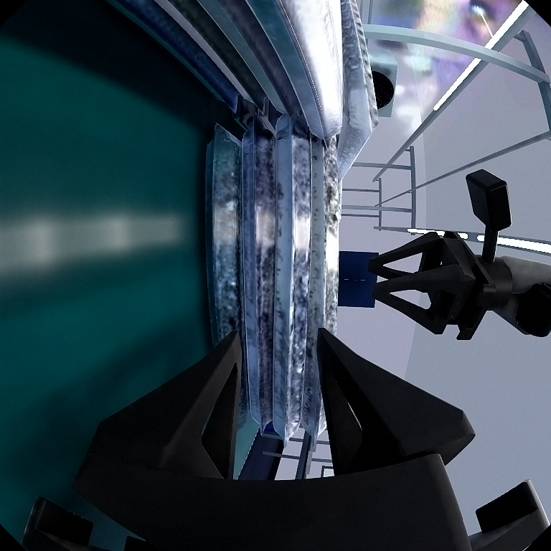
Where does pixel 348,133 sit, left or right, with respect to the gripper?

Right.

How do I reposition the tool tip sideways and up or down so it's aimed at pixel 270,419?

Left: 0.5 cm, down: 8.3 cm.

How far ahead of the fingertips is pixel 270,419, measured along the gripper's pointing direction?

0.9 cm.

what's the in-plane offset to pixel 326,260 from the tool tip's line

Right: 2.6 cm, up: 2.3 cm.

Determine the axial distance between the fingertips and pixel 348,133.

9.6 cm.

